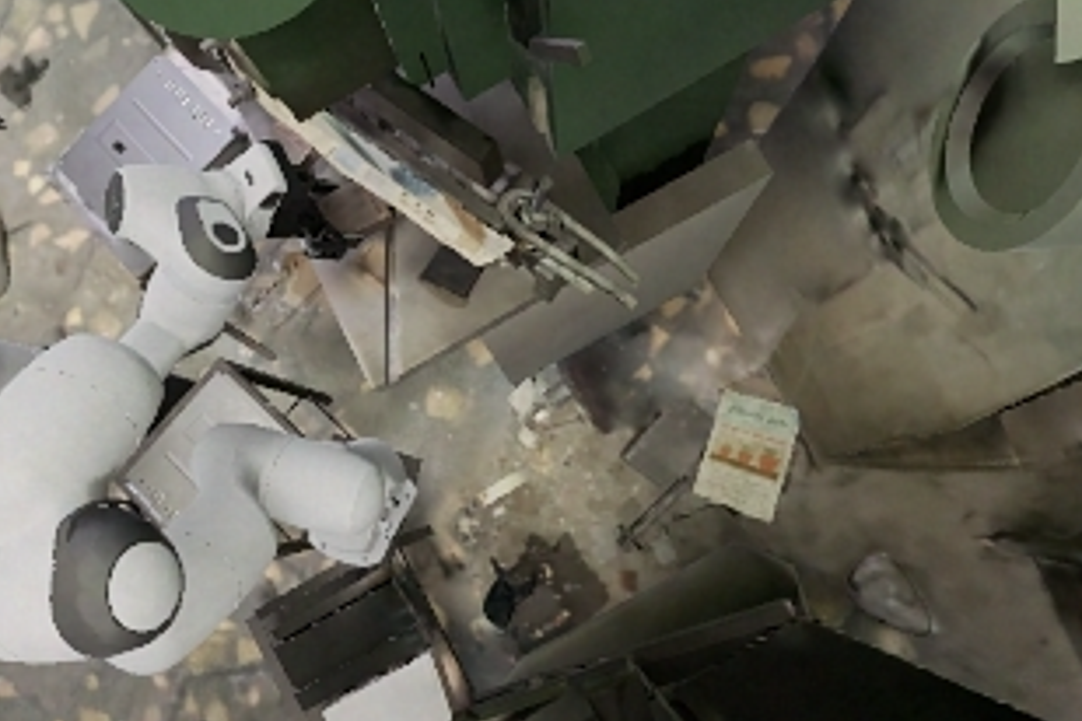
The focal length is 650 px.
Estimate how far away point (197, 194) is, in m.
0.754
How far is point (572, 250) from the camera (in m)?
0.854
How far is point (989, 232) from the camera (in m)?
0.508
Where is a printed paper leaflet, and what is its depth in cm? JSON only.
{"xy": [740, 432], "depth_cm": 167.9}
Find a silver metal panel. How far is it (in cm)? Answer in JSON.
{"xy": [180, 138], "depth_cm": 123.5}
